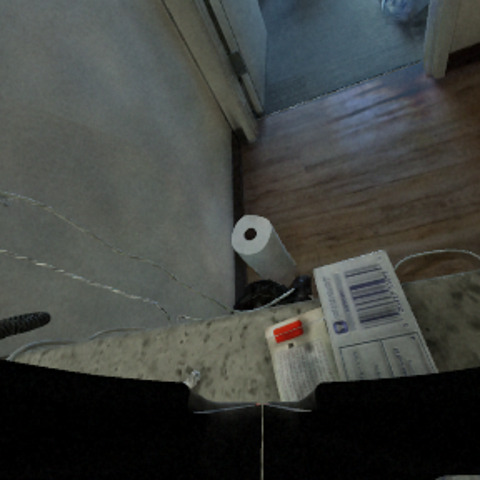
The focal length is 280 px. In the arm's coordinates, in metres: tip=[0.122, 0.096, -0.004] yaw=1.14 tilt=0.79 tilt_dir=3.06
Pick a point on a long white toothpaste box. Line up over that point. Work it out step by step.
Long white toothpaste box: pixel (359, 304)
Going straight down, the gripper lands at: (303, 412)
Error right in the image ≈ 0.030 m
Error up in the image ≈ 0.040 m
Image right, in the arm's axes = (cos(yaw), sin(yaw)) = (cos(1.14), sin(1.14)) = (0.418, 0.909)
Image up, in the arm's axes = (-sin(yaw), cos(yaw)) = (-0.909, 0.418)
Move = error right · image right + error up · image up = 0.030 · (0.418, 0.909) + 0.040 · (-0.909, 0.418) = (-0.024, 0.044) m
New position = tip + move = (0.122, 0.096) + (-0.024, 0.044) = (0.098, 0.140) m
Length of the move = √((-0.024)² + 0.044²) = 0.050 m
Lined up before the move (within 0.02 m)? 0.050 ≥ 0.02, so no
